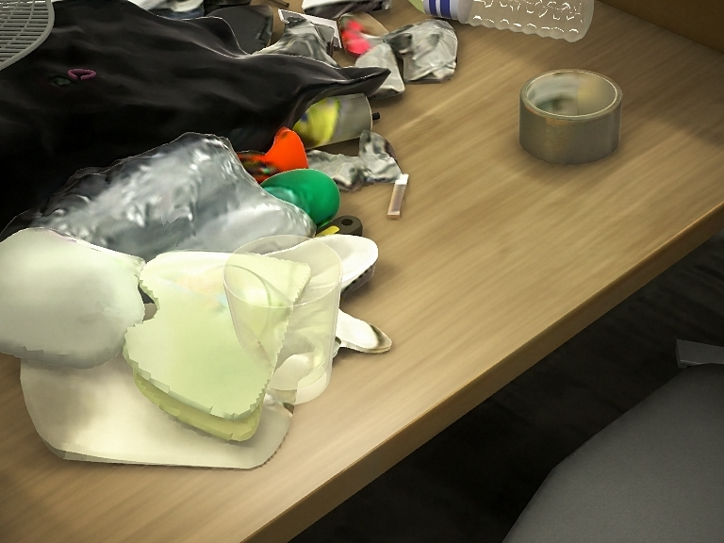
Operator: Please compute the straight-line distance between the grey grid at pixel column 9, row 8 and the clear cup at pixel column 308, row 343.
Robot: 1.6 ft
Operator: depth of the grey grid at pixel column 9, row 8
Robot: 5.7 ft
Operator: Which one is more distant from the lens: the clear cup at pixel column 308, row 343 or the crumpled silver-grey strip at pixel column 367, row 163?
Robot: the crumpled silver-grey strip
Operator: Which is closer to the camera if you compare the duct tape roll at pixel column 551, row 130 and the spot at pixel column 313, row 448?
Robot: the spot at pixel column 313, row 448
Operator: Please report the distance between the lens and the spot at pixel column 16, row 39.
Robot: 5.5 ft
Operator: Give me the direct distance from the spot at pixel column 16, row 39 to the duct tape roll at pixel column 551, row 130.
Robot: 1.5 ft
